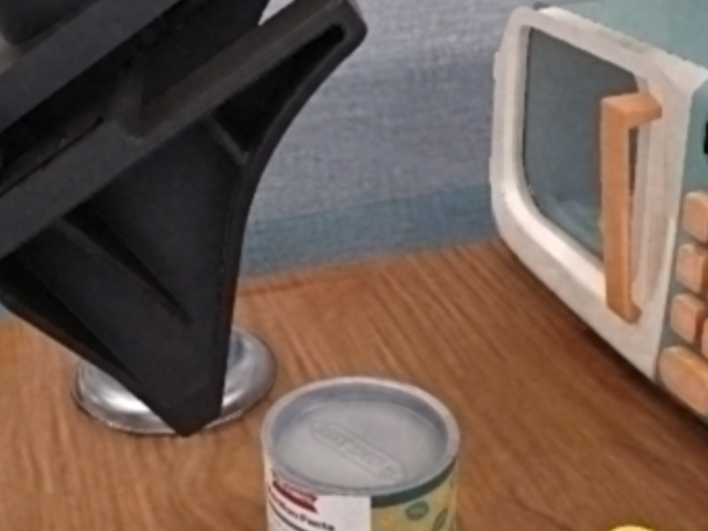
I need to know which of the spot at (621, 423) and the spot at (521, 290) is farther from the camera. Reply in plain English. The spot at (521, 290) is deeper.
Depth to the spot at (242, 148), please. Reply in plain English. Estimated at 244 mm.
hey which is further back, the spot at (98, 321) or the spot at (402, 457)
Reply in plain English. Looks like the spot at (402, 457).
Estimate how far from the lens the spot at (21, 140) is. Reply in plain English. Somewhere near 263 mm.
i need the depth for the spot at (656, 82)
Reply in plain English. 465 mm from the camera.
Find the distance between the spot at (21, 140) and the spot at (402, 457). Reply in plain English. roughly 185 mm
